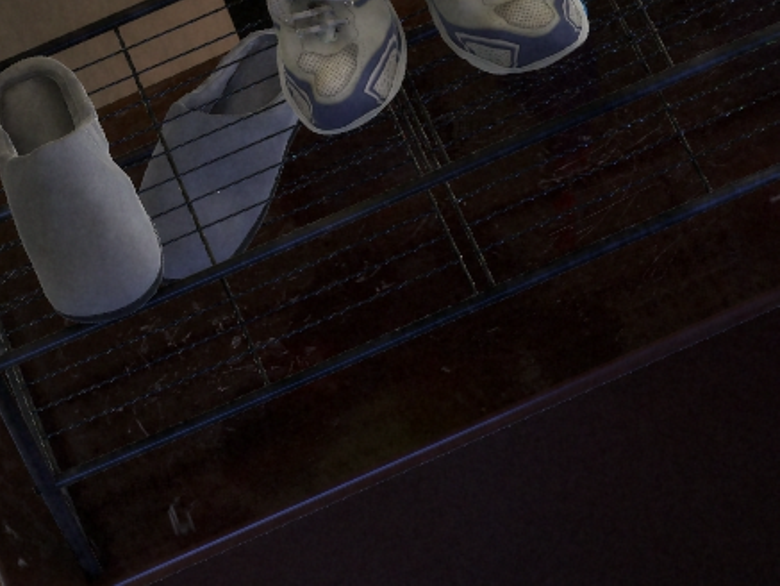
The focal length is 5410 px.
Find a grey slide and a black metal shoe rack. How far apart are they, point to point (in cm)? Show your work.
Grey slide: at (56, 172), depth ≈ 431.8 cm
Black metal shoe rack: at (43, 460), depth ≈ 443.5 cm
Difference in the image plane ≈ 23.5 cm
Depth difference = 443.5 - 431.8 = 11.7 cm
Distance = √(difference in the image plane² + depth difference²) = √(23.5² + 11.7²) = 26.3 cm
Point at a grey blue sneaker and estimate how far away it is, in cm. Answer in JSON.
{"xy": [332, 24], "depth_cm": 436.1}
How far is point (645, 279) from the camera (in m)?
4.607
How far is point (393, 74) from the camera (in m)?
4.368
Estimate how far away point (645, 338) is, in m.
4.572
